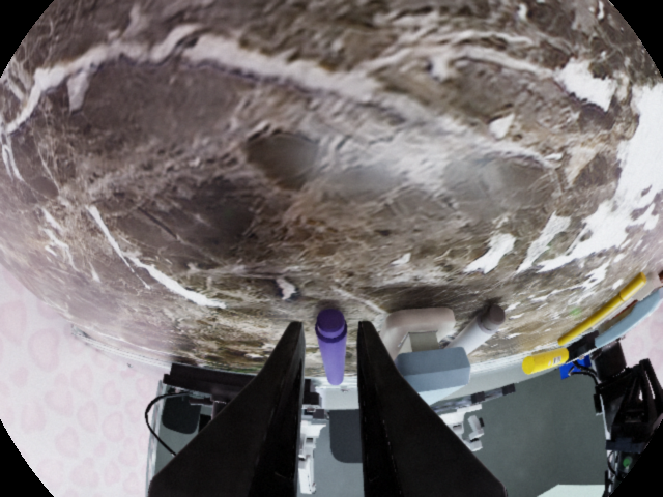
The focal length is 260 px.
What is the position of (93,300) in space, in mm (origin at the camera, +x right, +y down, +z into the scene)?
(-171, 38, 126)

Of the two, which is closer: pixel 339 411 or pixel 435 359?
pixel 435 359

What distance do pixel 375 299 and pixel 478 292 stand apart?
4.9 centimetres

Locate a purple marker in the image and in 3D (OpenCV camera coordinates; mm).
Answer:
(335, 356), at (2, 57, 127)

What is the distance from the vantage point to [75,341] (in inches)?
10.19

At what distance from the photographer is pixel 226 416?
0.049 meters

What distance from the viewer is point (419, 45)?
0.034 meters

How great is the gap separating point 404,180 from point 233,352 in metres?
0.182

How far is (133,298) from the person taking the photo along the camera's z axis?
115 mm

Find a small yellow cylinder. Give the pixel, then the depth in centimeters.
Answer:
(527,363), 25.6 centimeters

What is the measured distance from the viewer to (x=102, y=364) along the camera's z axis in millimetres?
311

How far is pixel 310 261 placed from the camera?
0.278 feet

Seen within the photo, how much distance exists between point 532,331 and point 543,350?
0.532 ft

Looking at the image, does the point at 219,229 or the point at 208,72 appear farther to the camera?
the point at 219,229

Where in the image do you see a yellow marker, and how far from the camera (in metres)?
[564, 340], 0.197 metres

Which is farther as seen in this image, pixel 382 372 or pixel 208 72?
pixel 382 372

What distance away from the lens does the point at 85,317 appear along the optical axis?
0.163 metres

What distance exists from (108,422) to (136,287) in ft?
1.625

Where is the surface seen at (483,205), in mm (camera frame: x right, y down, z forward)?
(44, -12, 64)

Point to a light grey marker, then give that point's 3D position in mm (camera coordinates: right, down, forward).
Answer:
(477, 331), at (79, 45, 118)

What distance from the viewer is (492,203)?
0.208ft
